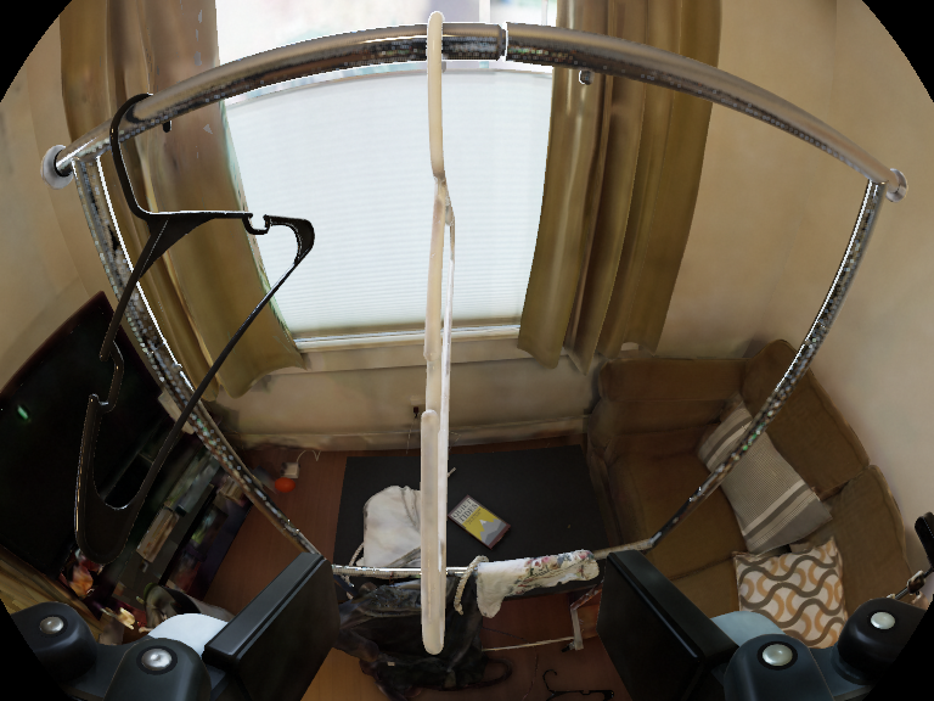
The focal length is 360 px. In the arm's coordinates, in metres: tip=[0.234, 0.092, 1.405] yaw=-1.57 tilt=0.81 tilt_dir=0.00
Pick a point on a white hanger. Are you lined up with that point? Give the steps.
White hanger: at (434, 568)
Spot straight below the gripper: (466, 662)
Gap right in the image ≈ -0.012 m
Gap up in the image ≈ 0.020 m
Image right, in the arm's axes = (cos(yaw), sin(yaw)) = (cos(-1.57), sin(-1.57)) = (0.001, -1.000)
Image up, in the arm's axes = (-sin(yaw), cos(yaw)) = (1.000, 0.001)
Move = gap right × image right + gap up × image up = -0.012 × (0.001, -1.000) + 0.020 × (1.000, 0.001) = (0.020, 0.012) m
New position = tip + move = (0.234, 0.092) + (0.020, 0.012) = (0.254, 0.104) m
Distance to move = √(0.020² + 0.012²) = 0.023 m
Lined up (within 0.02 m)? 0.023 ≥ 0.02, so no
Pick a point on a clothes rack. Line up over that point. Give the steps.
Clothes rack: at (595, 56)
Spot straight below the gripper: (466, 662)
Gap right in the image ≈ 0.067 m
Gap up in the image ≈ 0.185 m
Image right, in the arm's axes = (cos(yaw), sin(yaw)) = (cos(-1.57), sin(-1.57)) = (0.001, -1.000)
Image up, in the arm's axes = (-sin(yaw), cos(yaw)) = (1.000, 0.001)
Move = gap right × image right + gap up × image up = 0.067 × (0.001, -1.000) + 0.185 × (1.000, 0.001) = (0.185, -0.067) m
New position = tip + move = (0.234, 0.092) + (0.185, -0.067) = (0.419, 0.025) m
Distance to move = √(0.185² + (-0.067)²) = 0.197 m
Lined up already (within 0.02 m)? 0.197 ≥ 0.02, so no
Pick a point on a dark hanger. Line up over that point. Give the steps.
Dark hanger: at (97, 517)
Spot straight below the gripper: (466, 662)
Gap right in the image ≈ -0.228 m
Gap up in the image ≈ 0.010 m
Image right, in the arm's axes = (cos(yaw), sin(yaw)) = (cos(-1.57), sin(-1.57)) = (0.001, -1.000)
Image up, in the arm's axes = (-sin(yaw), cos(yaw)) = (1.000, 0.001)
Move = gap right × image right + gap up × image up = -0.228 × (0.001, -1.000) + 0.010 × (1.000, 0.001) = (0.010, 0.228) m
New position = tip + move = (0.234, 0.092) + (0.010, 0.228) = (0.244, 0.320) m
Distance to move = √(0.010² + 0.228²) = 0.228 m
Lined up already (within 0.02 m)? 0.228 ≥ 0.02, so no
